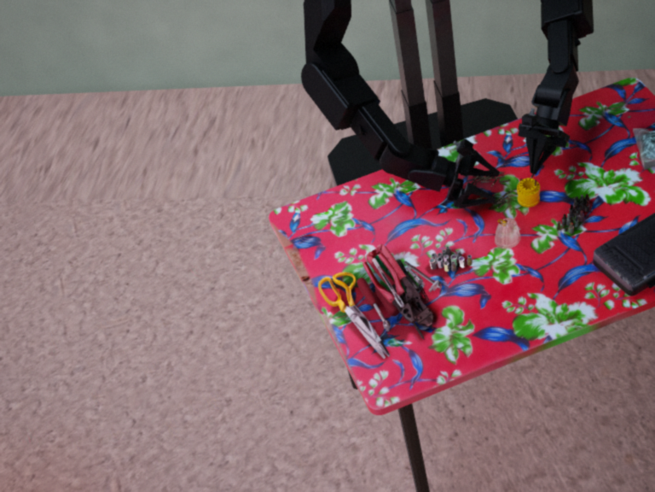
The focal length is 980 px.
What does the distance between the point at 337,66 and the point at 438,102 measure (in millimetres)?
573

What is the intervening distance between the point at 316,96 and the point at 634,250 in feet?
2.559

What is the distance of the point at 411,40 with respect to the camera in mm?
2501

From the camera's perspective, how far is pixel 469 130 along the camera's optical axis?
3.066 meters

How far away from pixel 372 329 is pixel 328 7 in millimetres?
717

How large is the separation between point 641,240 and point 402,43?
837 millimetres

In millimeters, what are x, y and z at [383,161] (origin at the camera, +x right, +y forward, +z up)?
(125, 2183, 188)

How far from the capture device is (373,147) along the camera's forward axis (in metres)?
2.194

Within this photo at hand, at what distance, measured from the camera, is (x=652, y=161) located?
2188 millimetres

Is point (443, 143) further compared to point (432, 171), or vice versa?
point (443, 143)

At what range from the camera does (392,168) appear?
85.75 inches

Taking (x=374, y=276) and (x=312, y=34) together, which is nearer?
(x=374, y=276)

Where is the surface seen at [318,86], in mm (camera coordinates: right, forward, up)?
(-20, 2226, 363)

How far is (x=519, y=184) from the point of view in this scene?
85.26 inches

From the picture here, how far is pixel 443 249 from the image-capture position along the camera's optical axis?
2.118m

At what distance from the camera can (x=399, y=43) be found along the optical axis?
2508mm
